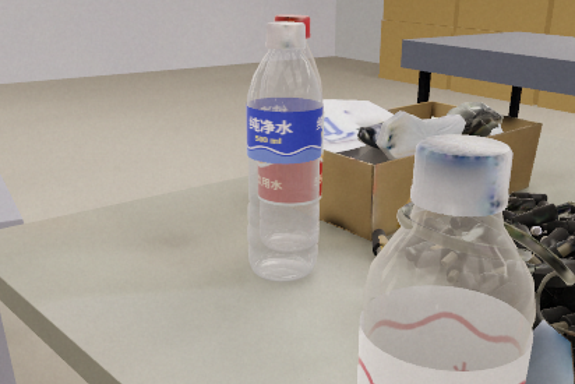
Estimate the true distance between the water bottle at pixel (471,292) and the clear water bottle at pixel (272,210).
37.9 centimetres

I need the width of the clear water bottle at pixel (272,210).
6.2 centimetres

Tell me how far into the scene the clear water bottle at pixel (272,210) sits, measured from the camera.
56.7 centimetres

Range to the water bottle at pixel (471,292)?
20.8 centimetres

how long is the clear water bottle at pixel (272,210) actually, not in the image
20.0 centimetres

